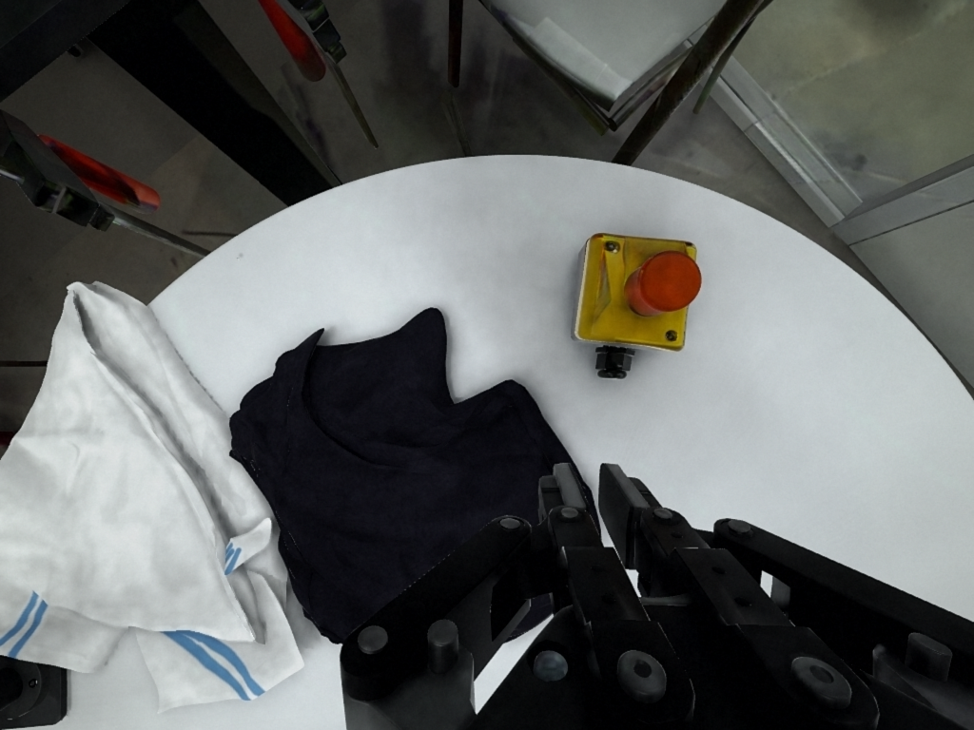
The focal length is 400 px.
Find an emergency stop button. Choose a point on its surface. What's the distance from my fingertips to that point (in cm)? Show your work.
Where the fingertips would meet: pixel (583, 488), depth ≈ 16.1 cm
Emergency stop button: pixel (613, 290), depth ≈ 27.5 cm
Forward = object depth - fingertip depth = 27.5 - 16.1 = 11.4 cm
Right of the fingertips ≈ 4.8 cm
Down from the fingertips ≈ -10.1 cm
Straight-line distance = √(forward² + right² + down²) = √(11.4² + 4.8² + (-10.1)²) = 16.0 cm
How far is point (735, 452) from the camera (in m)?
0.331
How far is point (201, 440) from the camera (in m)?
0.321
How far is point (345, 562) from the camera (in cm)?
30.8
